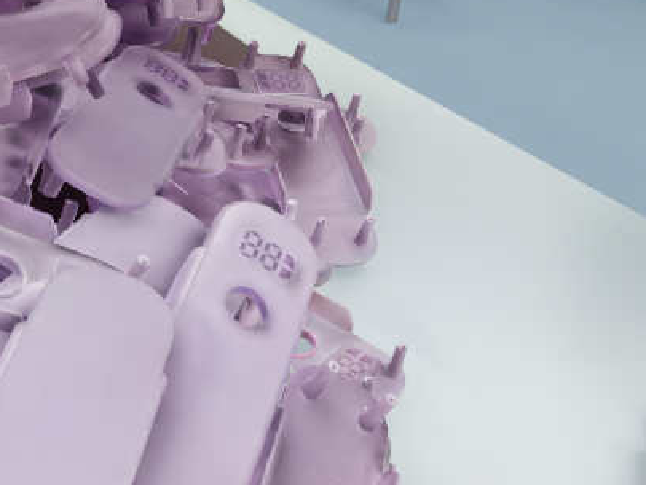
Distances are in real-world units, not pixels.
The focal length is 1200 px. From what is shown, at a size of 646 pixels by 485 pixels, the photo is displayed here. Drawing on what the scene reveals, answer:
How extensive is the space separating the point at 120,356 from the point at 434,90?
183.3cm

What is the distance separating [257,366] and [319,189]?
5.41 inches

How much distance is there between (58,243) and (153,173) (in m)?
0.038

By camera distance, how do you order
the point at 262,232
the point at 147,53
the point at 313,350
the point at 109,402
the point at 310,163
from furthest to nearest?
the point at 310,163 > the point at 147,53 > the point at 313,350 > the point at 262,232 > the point at 109,402

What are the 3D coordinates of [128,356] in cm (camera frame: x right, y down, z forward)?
(-3.7, 2.2, 23.0)

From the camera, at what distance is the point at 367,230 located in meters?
0.369

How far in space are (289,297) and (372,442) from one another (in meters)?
0.038

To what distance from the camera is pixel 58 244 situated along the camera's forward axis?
0.865 ft

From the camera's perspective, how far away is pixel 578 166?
1.913m

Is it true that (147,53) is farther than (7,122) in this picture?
Yes

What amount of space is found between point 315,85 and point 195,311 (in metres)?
0.179

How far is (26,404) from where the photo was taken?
0.706 feet

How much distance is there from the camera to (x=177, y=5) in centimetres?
39.1

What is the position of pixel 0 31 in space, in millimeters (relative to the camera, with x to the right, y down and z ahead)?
(-73, -48, 275)

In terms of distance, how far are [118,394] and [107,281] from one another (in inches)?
1.08

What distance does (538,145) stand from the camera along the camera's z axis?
6.371 feet

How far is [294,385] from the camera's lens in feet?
0.887

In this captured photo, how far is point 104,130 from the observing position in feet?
0.986

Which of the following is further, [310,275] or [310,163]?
[310,163]

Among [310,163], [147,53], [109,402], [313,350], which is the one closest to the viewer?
[109,402]

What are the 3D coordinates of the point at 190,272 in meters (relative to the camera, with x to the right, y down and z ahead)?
(-0.029, 0.006, 0.263)

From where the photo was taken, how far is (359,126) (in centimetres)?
41.5

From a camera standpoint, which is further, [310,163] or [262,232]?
[310,163]
